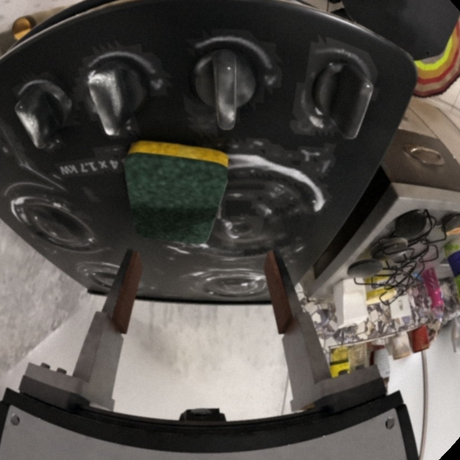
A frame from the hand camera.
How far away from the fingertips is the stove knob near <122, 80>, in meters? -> ~0.120 m
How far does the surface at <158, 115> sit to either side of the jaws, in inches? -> 1.2 in left
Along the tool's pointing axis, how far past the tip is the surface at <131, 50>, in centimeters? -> ~4.6 cm
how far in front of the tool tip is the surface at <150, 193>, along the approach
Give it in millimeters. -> ~61 mm
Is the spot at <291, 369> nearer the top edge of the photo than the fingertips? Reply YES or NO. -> NO
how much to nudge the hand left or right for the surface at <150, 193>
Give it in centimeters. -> 4.2 cm left
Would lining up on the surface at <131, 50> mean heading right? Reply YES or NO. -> NO
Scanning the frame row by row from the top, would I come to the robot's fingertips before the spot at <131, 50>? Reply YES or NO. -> NO
